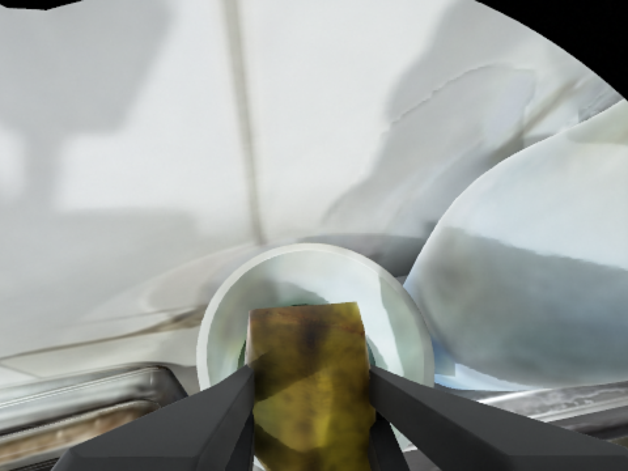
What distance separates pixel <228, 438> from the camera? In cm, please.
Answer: 6.5 cm from the camera.
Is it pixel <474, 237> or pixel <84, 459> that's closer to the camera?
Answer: It's pixel <84, 459>.
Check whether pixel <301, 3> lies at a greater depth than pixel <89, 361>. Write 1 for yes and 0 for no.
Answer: 0
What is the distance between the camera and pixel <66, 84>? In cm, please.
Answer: 10.7 cm.
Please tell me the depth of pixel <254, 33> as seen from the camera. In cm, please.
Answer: 10.9 cm, roughly.
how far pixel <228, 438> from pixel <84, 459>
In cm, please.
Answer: The distance is about 2.7 cm.
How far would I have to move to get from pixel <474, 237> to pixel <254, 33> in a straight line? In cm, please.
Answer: They're about 10.5 cm apart.
